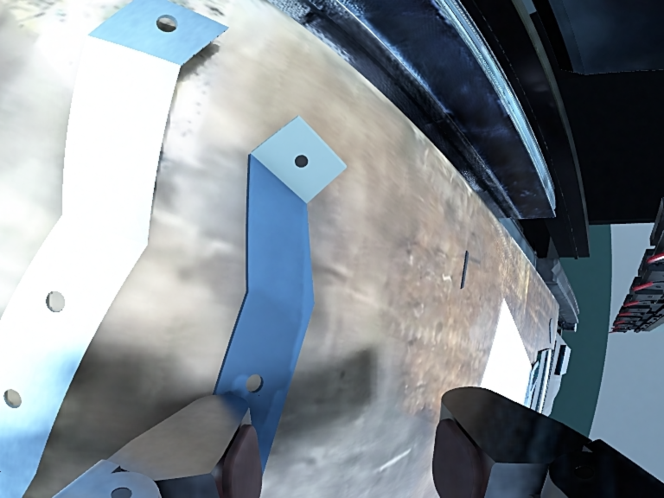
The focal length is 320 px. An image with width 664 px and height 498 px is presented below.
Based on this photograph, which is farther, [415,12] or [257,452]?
[415,12]

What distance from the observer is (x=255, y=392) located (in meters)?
0.116

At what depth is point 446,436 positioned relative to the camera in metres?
0.082

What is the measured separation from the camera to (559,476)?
0.045 metres

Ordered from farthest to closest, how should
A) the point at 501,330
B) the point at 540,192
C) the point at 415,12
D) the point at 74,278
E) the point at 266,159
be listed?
the point at 501,330 > the point at 540,192 > the point at 415,12 > the point at 266,159 > the point at 74,278

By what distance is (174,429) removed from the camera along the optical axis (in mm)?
77

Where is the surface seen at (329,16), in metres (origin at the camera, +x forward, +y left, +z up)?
(0.159, 0.001, 0.138)

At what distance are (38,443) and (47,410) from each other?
0.014 meters

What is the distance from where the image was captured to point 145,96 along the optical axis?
0.081 metres

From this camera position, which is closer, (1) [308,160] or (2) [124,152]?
(2) [124,152]

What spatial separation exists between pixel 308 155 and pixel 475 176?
0.793ft

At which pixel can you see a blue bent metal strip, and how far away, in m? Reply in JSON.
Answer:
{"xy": [267, 300], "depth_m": 0.122}

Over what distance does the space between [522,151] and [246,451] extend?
0.284 metres

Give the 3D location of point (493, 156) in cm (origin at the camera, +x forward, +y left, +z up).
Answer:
(25.9, -14.5, 8.3)

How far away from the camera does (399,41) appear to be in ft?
0.551

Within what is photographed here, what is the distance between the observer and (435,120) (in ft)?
0.772

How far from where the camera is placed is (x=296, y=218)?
0.132 meters

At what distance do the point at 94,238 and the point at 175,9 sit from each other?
0.081 metres
